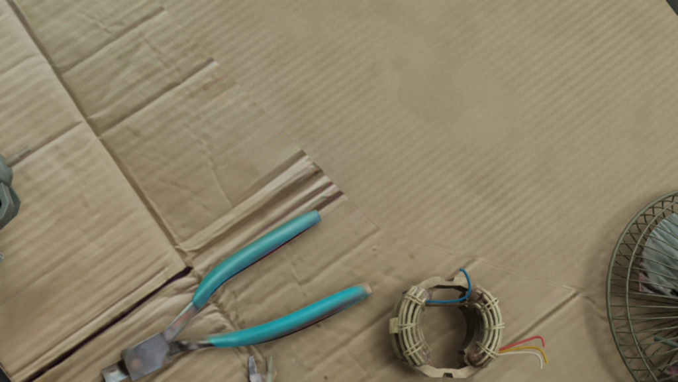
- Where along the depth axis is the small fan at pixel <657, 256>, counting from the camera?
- 73.4 cm.
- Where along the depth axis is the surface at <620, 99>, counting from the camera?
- 79.8 cm.
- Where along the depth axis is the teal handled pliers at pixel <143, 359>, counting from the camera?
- 70.5 cm.
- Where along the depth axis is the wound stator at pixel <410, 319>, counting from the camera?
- 68.0 cm.
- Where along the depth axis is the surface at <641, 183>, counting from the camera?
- 78.8 cm.
